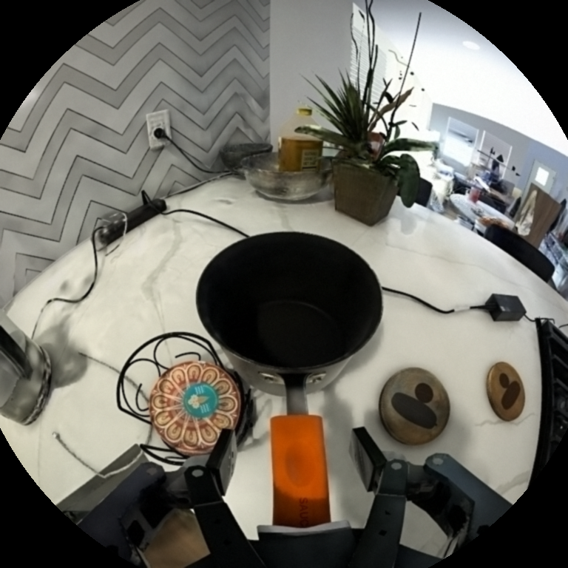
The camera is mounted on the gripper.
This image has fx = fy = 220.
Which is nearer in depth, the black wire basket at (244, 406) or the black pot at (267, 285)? It's the black wire basket.
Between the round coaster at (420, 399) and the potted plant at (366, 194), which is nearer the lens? The round coaster is the nearer one.
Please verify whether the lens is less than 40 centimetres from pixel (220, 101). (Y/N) N
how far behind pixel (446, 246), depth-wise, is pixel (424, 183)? By about 29.3 centimetres.
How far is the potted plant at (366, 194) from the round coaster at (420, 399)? Around 41.8 centimetres.
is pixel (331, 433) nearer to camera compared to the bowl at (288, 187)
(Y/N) Y
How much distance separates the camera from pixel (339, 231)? Around 47.0 centimetres.
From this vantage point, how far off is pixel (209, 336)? Looks like 27.8 centimetres.
